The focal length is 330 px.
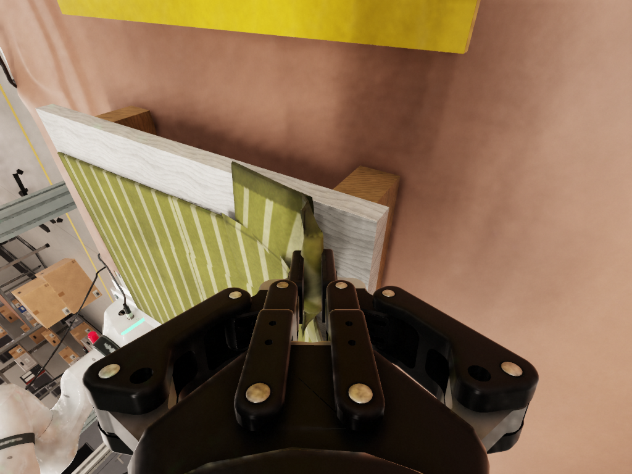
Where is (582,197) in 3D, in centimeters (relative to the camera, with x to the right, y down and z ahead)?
(18.5, -2.7, 22.9)

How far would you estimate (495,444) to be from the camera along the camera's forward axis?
0.095 m

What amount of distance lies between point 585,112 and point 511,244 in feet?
0.357

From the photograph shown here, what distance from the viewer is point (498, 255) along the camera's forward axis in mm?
285

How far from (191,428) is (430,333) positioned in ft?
0.252

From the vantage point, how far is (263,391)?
80 millimetres

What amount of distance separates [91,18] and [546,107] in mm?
506

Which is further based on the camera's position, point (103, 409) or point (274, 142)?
point (274, 142)

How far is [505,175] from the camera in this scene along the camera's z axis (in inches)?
9.77

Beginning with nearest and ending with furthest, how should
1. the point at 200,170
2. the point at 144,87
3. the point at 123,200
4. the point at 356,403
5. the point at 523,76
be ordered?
the point at 356,403 → the point at 523,76 → the point at 200,170 → the point at 123,200 → the point at 144,87

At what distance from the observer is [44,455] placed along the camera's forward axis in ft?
2.313

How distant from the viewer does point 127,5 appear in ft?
0.851

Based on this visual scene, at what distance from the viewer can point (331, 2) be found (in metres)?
0.178

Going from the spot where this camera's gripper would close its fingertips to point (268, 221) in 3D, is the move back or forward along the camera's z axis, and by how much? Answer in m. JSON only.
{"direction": "forward", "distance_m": 0.056}

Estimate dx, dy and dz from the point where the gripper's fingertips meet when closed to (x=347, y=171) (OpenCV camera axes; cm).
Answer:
(3.2, -8.0, 14.3)

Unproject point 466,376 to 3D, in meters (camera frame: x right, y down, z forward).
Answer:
(0.041, 0.038, 0.090)

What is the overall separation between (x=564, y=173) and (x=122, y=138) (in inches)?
14.60

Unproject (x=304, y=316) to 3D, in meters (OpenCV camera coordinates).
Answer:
(-0.007, 0.047, 0.192)

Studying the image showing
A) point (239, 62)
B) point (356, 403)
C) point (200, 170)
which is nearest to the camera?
point (356, 403)

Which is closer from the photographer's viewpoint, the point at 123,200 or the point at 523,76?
the point at 523,76

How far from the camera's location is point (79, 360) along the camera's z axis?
806 millimetres

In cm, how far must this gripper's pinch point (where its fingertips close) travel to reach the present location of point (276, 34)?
14.6

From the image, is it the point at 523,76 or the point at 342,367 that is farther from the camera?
the point at 523,76

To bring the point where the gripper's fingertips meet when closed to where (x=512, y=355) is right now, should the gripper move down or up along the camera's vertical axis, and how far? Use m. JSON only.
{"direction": "down", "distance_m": 0.020}

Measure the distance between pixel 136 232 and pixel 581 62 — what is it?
445 mm

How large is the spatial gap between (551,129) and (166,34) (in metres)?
0.376

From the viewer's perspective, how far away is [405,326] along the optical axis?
13.4 centimetres
